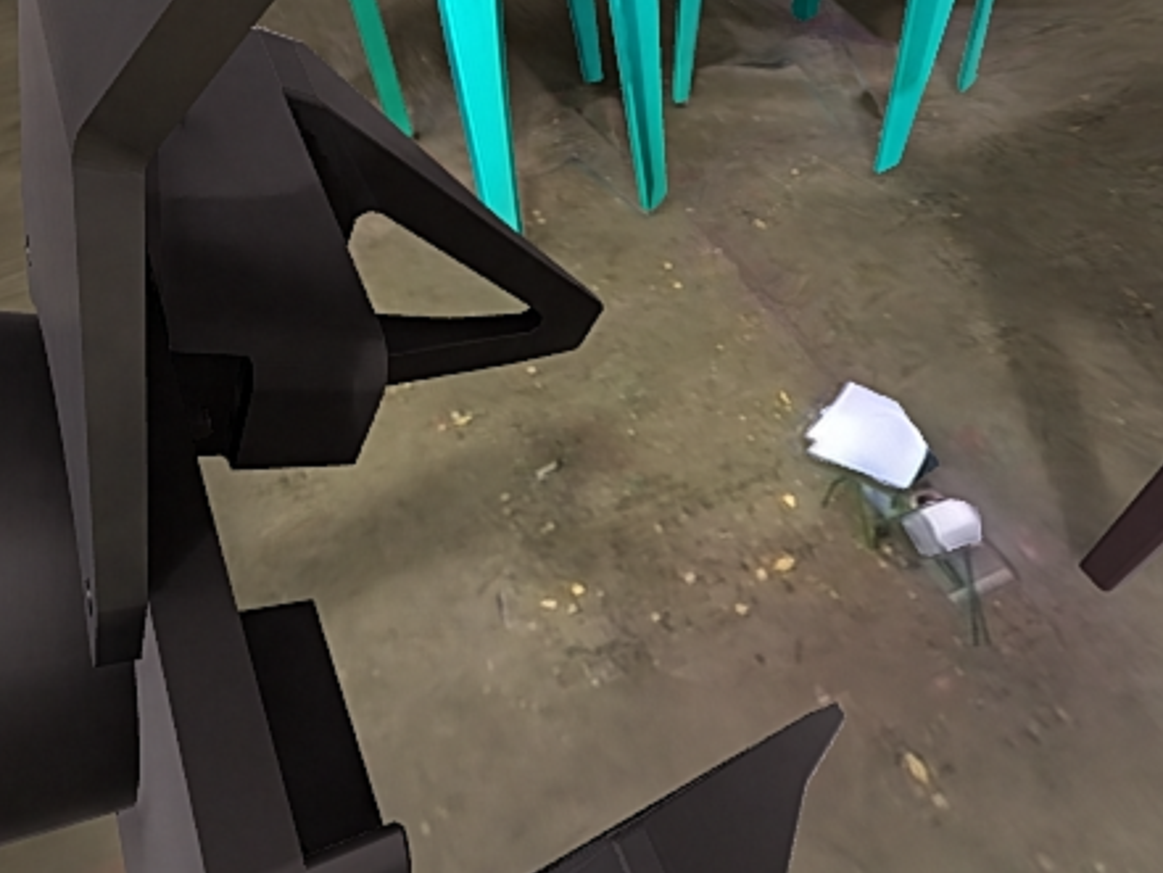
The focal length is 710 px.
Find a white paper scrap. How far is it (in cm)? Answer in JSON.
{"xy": [842, 436], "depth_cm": 78.9}
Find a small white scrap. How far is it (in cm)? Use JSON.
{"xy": [942, 518], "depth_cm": 71.5}
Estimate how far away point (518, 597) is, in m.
0.75
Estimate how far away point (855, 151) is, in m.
1.15
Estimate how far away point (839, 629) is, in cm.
70.0
